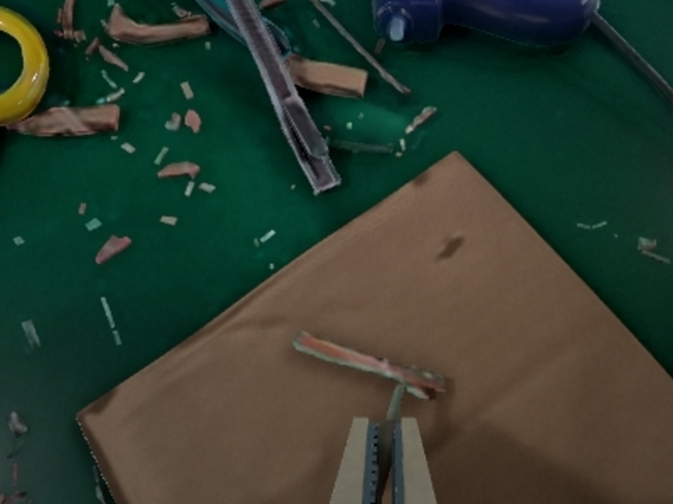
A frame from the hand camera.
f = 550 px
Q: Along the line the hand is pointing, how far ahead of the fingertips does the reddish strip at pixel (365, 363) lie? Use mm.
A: 36 millimetres
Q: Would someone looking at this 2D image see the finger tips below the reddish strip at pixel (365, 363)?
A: yes
